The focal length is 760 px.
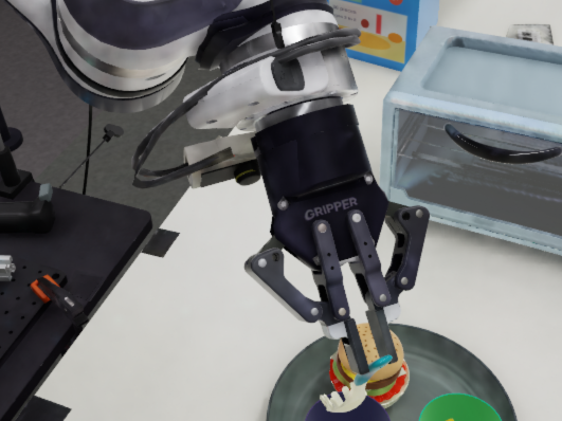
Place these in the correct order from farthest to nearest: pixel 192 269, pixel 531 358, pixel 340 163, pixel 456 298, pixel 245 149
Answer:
pixel 192 269 > pixel 456 298 > pixel 531 358 > pixel 245 149 > pixel 340 163

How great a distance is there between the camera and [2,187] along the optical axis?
3.812ft

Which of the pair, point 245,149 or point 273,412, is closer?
point 245,149

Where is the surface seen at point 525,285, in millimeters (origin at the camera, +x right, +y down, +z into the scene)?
(298, 91, 926)

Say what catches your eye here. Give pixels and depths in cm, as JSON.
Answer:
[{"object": "pasta server", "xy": [359, 380], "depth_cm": 54.2}]

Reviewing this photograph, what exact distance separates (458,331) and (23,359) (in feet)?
1.741

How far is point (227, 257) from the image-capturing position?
988 millimetres

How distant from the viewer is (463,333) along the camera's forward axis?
0.876 m

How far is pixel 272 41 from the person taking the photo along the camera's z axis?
1.574 ft

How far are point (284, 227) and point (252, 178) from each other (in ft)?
0.298

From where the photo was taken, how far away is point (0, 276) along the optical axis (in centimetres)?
101.2

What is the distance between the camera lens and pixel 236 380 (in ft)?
2.770

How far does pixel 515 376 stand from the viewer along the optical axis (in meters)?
0.830

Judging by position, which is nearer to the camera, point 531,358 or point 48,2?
point 48,2

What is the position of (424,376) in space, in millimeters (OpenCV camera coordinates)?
(157, 181, 827)

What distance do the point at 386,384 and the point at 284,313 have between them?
0.644ft

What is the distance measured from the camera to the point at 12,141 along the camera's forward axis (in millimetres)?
1263

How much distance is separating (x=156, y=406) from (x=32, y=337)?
0.233 m
